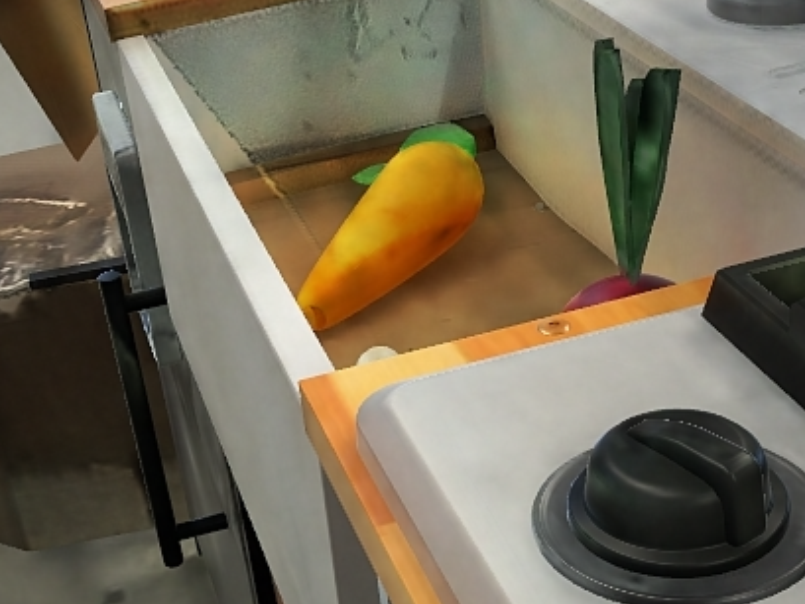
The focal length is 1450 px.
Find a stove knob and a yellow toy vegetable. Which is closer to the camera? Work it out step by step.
Stove knob: at (660, 512), depth ~ 24.1 cm
Yellow toy vegetable: at (424, 183), depth ~ 56.4 cm
Depths: 24.1 < 56.4
Answer: stove knob
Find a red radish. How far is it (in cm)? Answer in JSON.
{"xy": [642, 162], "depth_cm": 41.2}
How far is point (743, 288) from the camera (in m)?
0.294
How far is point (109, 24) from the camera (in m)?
0.614
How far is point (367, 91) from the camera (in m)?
0.653
